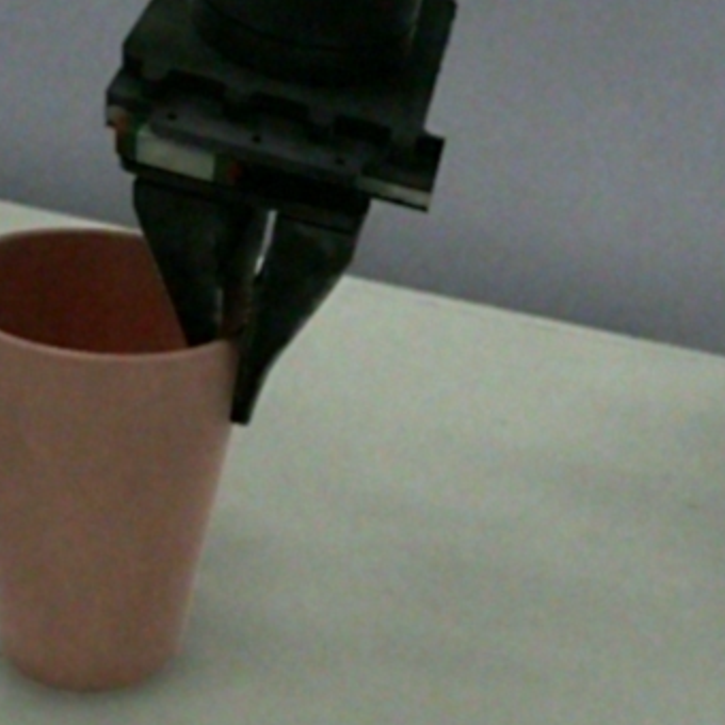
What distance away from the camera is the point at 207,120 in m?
0.28

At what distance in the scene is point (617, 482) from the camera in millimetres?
559

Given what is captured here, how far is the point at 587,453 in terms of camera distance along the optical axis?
0.58 m

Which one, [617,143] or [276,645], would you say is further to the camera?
[617,143]

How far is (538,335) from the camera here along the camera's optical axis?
717 mm

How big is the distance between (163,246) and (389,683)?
0.18 m

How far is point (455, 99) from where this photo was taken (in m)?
0.73

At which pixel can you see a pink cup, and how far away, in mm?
[114, 491], 321 mm

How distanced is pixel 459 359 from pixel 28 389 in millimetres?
386

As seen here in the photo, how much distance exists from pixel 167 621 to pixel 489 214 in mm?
457

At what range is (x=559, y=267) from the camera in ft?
2.52

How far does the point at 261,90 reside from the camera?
28.2cm

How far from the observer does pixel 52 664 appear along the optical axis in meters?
0.36

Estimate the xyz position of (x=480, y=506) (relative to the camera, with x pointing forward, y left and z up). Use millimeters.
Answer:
(516, -54, -66)

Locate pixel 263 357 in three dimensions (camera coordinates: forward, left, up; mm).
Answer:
(319, 27, 1)

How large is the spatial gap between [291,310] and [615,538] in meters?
0.26
